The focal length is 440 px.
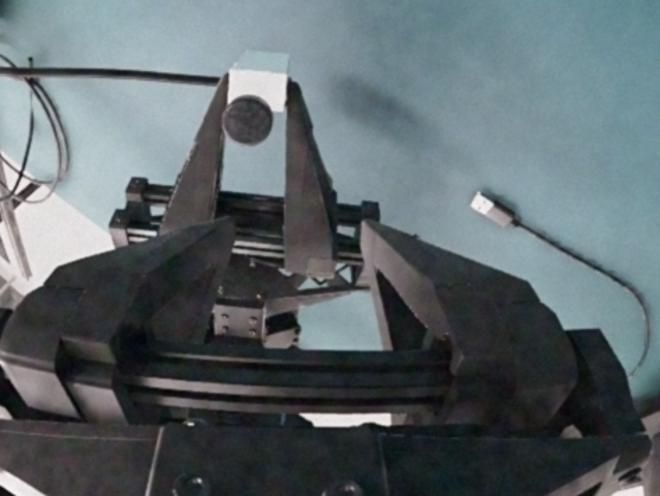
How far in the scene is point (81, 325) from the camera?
0.07 meters

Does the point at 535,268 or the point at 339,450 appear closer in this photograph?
the point at 339,450

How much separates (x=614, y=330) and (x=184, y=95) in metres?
0.41

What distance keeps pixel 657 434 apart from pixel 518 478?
1.403 ft

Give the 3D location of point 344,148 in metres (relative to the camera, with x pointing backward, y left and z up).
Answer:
(-0.309, -0.011, 0.071)

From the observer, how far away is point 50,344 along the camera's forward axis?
2.78 inches

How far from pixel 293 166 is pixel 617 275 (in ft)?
0.85

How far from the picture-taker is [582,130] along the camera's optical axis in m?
0.23

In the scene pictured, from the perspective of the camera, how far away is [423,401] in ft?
0.28

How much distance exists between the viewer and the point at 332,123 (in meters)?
0.30

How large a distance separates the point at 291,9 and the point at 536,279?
266 millimetres

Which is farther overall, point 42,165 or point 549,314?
point 42,165

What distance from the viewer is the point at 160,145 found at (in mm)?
377

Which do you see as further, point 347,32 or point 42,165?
point 42,165

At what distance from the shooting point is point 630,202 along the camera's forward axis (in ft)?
0.81

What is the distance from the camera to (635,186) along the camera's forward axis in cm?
23.8

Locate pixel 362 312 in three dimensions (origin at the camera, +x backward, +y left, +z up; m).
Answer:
(-0.433, -0.032, -0.064)
